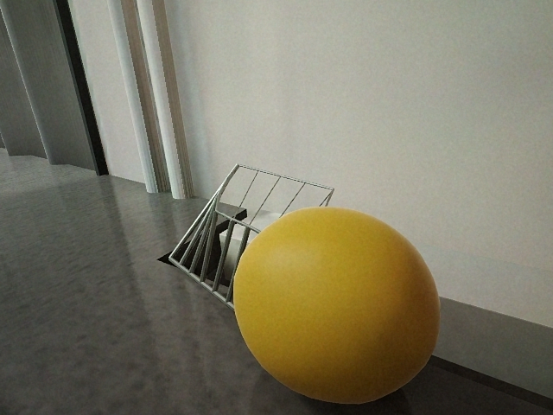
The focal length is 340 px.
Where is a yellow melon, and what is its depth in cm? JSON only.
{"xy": [332, 324], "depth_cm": 10.1}
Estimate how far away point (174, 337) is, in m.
0.17
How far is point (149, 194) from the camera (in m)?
0.39
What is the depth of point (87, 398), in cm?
14.4
